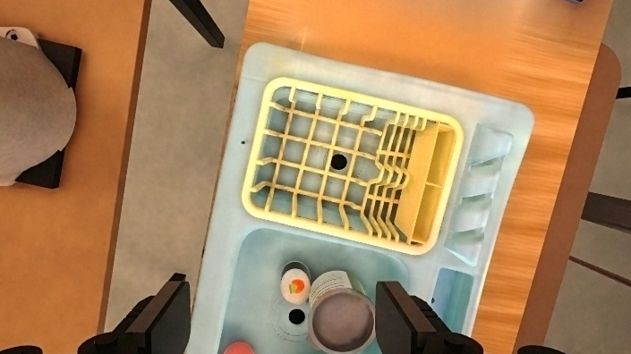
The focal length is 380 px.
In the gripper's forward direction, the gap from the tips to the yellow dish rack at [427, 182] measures 218 mm.
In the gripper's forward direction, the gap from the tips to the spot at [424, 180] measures 216 mm.
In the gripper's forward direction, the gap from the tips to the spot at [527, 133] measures 222 mm.
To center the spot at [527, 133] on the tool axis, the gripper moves 220 mm right and 60 mm up.
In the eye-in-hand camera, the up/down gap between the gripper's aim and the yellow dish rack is 16 mm up.
